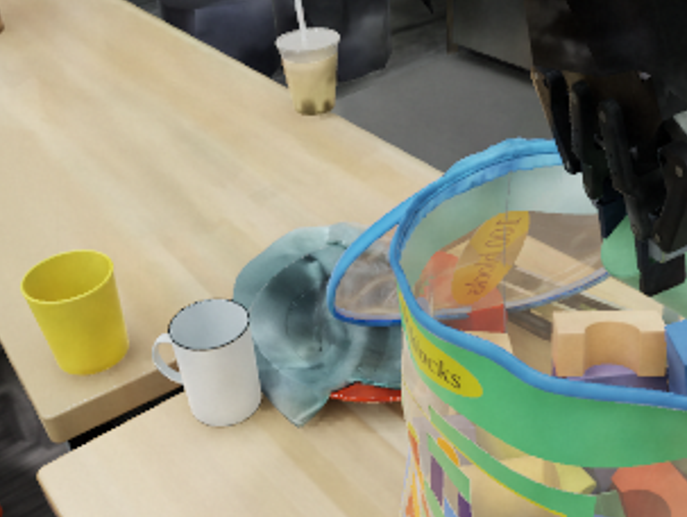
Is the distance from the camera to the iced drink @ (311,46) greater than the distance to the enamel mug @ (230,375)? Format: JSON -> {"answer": true}
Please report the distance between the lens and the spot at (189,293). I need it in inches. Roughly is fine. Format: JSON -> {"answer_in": 36}
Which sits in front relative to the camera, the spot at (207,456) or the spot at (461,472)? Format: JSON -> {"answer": "spot at (461,472)"}
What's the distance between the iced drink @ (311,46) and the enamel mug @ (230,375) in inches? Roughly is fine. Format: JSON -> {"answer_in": 27}
